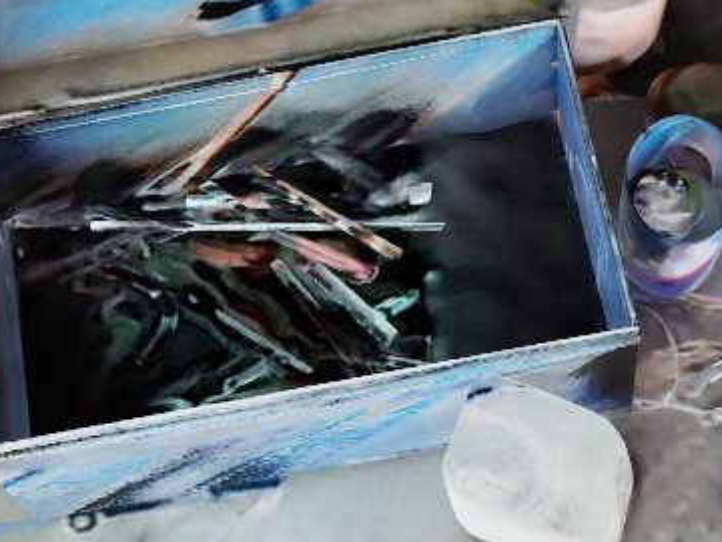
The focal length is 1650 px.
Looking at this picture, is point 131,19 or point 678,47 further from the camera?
point 678,47

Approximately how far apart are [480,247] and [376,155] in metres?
0.131

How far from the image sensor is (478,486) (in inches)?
48.59

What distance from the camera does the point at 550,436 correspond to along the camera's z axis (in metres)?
1.234

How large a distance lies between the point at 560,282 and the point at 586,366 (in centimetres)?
15.1

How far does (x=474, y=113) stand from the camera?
1.466 metres

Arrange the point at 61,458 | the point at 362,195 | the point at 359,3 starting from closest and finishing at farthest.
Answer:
the point at 61,458 → the point at 359,3 → the point at 362,195

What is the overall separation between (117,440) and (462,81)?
0.426m

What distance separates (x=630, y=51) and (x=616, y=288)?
0.973 feet

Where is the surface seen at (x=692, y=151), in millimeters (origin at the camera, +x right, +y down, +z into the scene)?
(283, -102, 1399)

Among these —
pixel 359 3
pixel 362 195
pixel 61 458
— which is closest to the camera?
pixel 61 458

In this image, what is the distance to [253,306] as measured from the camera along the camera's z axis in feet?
4.692

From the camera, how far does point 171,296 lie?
4.727 ft

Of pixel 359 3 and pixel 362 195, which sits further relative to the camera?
pixel 362 195

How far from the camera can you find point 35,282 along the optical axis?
1.464 meters

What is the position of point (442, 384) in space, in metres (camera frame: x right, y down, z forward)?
(0.063, 0.088, 1.272)

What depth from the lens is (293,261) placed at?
144.5 cm

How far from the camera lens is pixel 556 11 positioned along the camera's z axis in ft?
4.488

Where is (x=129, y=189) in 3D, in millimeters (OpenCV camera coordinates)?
(-207, -73, 1485)

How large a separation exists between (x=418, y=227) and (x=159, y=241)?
229mm

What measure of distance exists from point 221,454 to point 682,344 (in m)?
0.410

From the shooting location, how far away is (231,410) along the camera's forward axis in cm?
125.1

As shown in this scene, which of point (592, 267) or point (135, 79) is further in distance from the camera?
point (592, 267)
